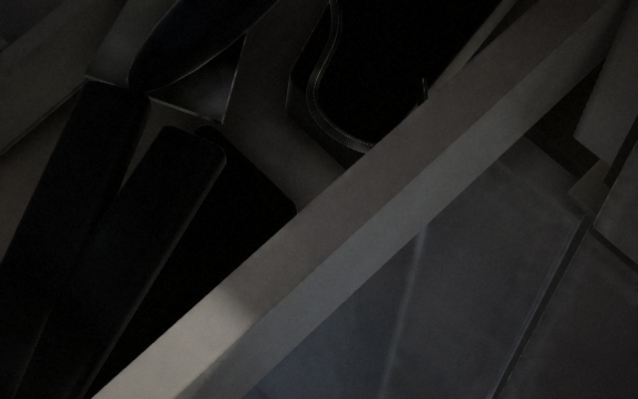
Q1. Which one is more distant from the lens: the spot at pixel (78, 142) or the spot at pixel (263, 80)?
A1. The spot at pixel (263, 80)

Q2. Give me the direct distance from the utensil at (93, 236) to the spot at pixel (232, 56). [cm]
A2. 7.8 centimetres

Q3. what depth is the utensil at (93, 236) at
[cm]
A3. 34.5 centimetres

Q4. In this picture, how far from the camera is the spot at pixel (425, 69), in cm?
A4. 39.8 centimetres

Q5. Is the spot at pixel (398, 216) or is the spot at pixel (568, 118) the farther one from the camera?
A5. The spot at pixel (568, 118)

